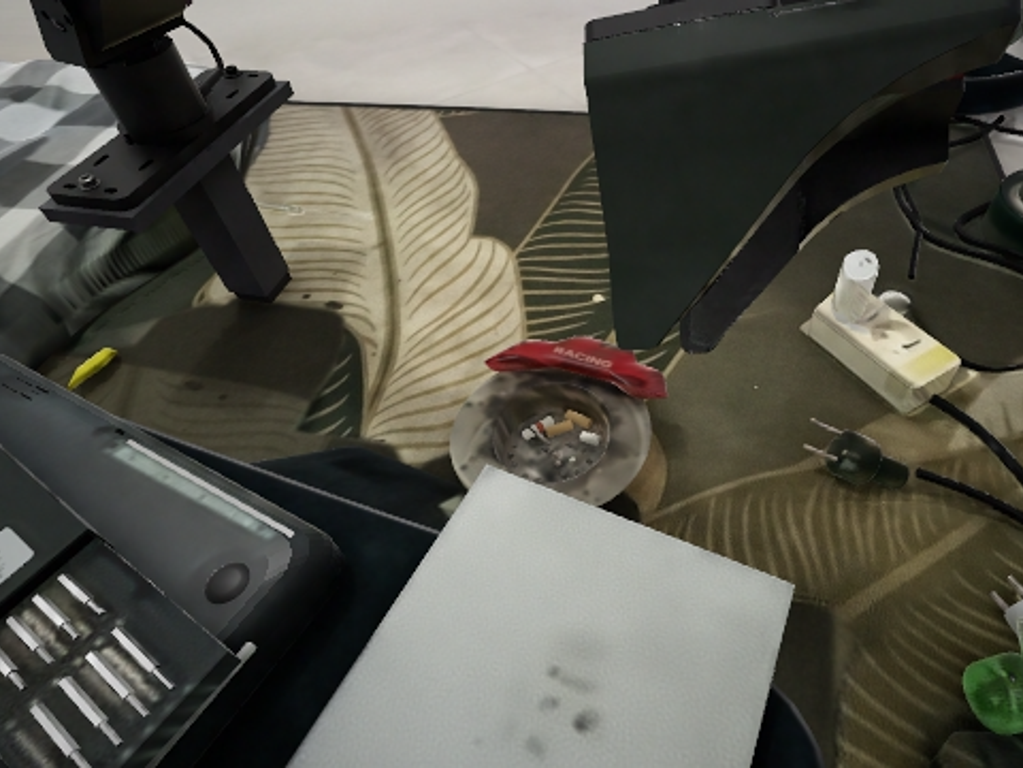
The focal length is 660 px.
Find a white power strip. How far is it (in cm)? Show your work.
Position in the image: (862, 348)
Opposite edges: (859, 379), (903, 318)
Size in pixels = √((903 - 859)² + (379 - 318)²) = 75 px
Actual size ≈ 6.4 cm
Distance = focal length × actual size / size in pixels = 660 × 6.4 / 75 = 56.3 cm
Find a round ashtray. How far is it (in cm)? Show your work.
Position in the image: (486, 432)
Opposite edges: (462, 404), (652, 430)
Size in pixels = √((652 - 462)² + (430 - 404)²) = 192 px
Actual size ≈ 14.0 cm
Distance = focal length × actual size / size in pixels = 660 × 14.0 / 192 = 48.1 cm
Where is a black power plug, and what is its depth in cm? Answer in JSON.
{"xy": [853, 453], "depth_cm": 45.2}
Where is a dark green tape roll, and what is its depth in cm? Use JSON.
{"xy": [1019, 222], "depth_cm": 60.3}
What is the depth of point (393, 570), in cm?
24.0
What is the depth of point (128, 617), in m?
0.19
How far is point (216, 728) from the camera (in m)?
0.20
